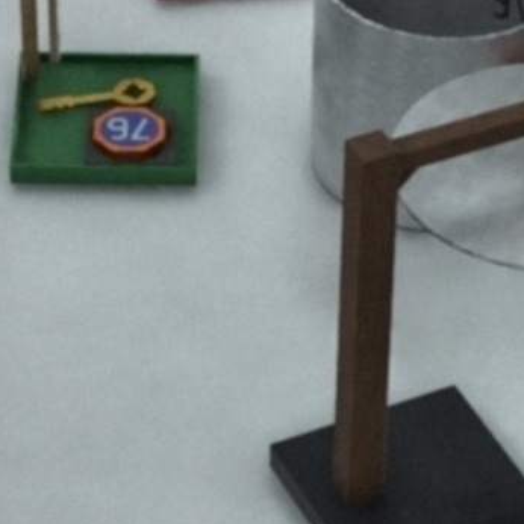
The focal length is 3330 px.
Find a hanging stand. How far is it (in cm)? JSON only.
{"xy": [453, 468], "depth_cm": 189.9}
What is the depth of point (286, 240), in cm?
207.0
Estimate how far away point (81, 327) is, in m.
1.99
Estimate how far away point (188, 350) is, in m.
1.99
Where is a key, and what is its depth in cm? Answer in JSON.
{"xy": [97, 99], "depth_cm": 214.2}
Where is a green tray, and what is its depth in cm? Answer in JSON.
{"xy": [174, 79], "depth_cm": 217.1}
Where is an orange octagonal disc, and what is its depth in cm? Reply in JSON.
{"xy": [138, 144], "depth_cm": 209.4}
